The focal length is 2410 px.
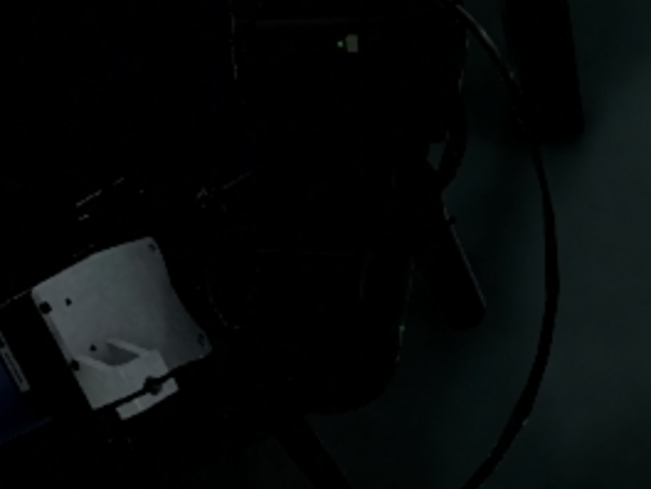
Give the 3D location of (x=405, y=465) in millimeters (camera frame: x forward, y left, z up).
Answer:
(1778, -58, -161)

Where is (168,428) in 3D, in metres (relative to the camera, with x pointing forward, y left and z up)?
(1.200, 0.078, -0.091)

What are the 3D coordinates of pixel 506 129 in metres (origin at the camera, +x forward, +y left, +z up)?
(1.888, -0.139, 0.089)

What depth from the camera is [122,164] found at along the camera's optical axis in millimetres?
1403

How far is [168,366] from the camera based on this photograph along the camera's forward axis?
36.24 inches

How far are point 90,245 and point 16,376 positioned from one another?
0.283ft

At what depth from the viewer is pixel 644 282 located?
1813mm

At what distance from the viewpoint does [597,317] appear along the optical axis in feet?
5.926

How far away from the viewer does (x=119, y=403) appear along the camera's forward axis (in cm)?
91.5

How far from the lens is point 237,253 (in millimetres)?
934

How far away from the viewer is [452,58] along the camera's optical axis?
34.73 inches

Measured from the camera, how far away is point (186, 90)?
4.634 feet

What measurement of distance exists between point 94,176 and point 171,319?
1.577ft

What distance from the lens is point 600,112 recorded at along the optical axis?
1881 millimetres
